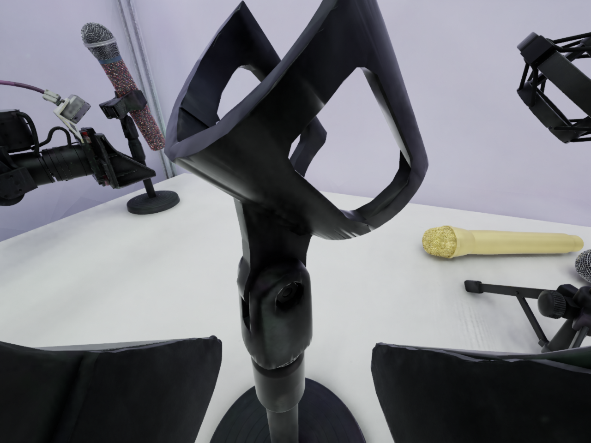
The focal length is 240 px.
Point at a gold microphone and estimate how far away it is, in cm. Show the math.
Position in the image: (498, 243)
Opposite edges: (422, 242), (583, 242)
Span in the image = 583 - 422 = 161 px
True span ≈ 23.9 cm
Depth = focal length * true span / span in the image = 240 * 23.9 / 161 = 35.6 cm
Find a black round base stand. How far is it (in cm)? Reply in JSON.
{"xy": [203, 141], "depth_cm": 3.6}
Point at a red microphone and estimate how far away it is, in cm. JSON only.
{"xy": [121, 82], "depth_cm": 46.1}
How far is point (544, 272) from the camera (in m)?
0.343
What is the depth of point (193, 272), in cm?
36.0
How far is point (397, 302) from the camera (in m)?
0.301
